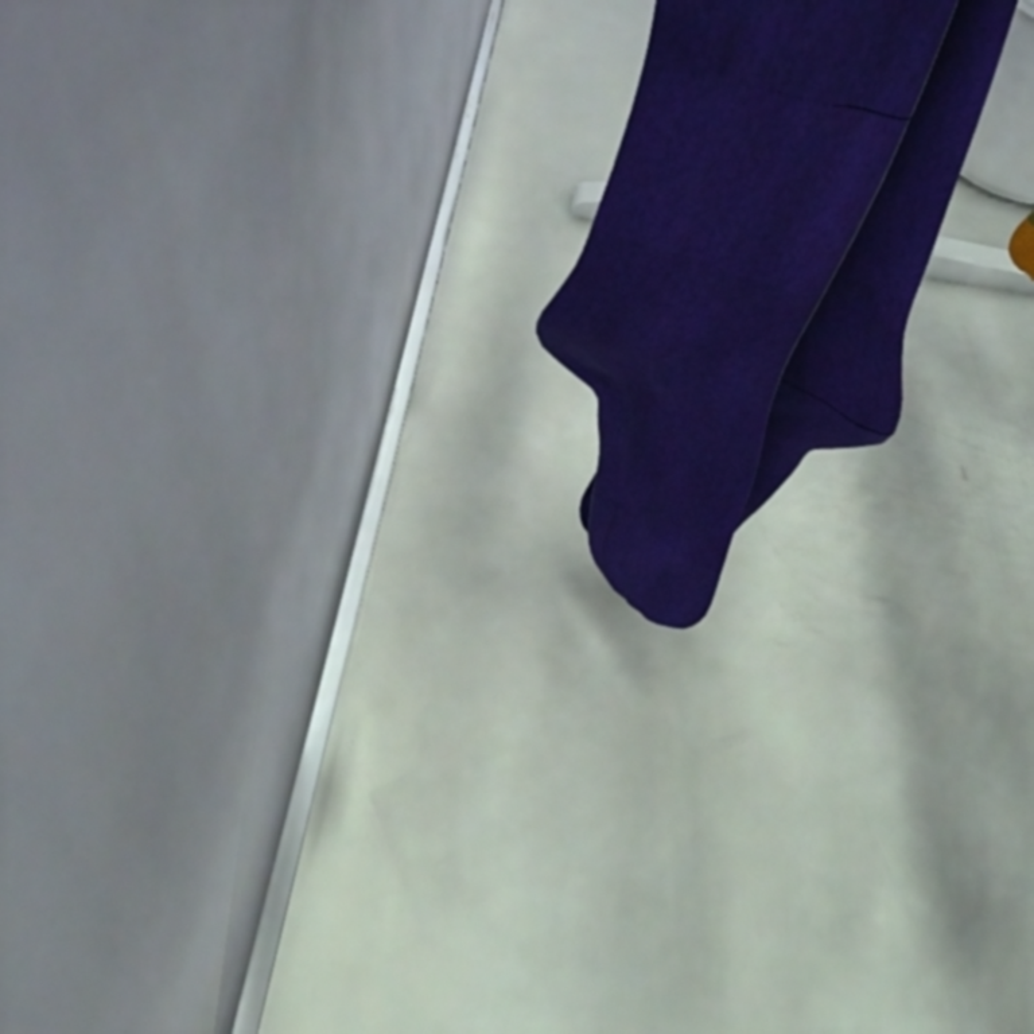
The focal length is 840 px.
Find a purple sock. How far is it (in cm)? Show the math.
Pixel: (680, 234)
Endpoints: (592, 224), (812, 314)
Size in the image = √((812 − 592)² + (314 − 224)²) = 238 px
Actual size ≈ 7.4 cm
Depth = focal length × actual size / size in the image = 840 × 7.4 / 238 = 26.1 cm
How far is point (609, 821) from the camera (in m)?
0.383
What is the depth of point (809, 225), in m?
0.239
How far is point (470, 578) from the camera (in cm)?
44.8
